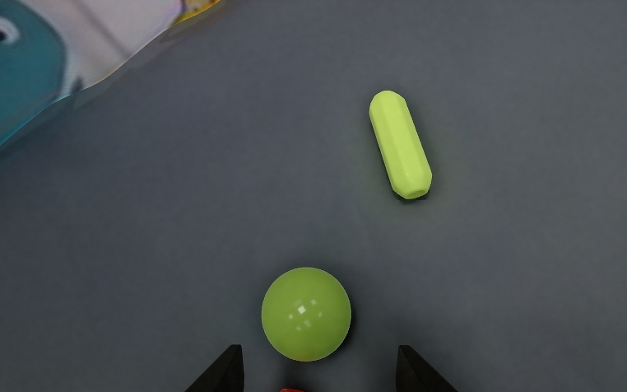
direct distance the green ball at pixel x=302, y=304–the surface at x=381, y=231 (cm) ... 5.9
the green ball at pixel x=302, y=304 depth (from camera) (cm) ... 13.1
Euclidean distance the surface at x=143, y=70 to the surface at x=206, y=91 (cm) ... 4.6
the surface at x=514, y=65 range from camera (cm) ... 19.8
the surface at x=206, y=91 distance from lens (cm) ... 21.4
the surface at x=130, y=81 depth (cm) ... 22.3
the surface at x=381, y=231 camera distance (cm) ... 17.3
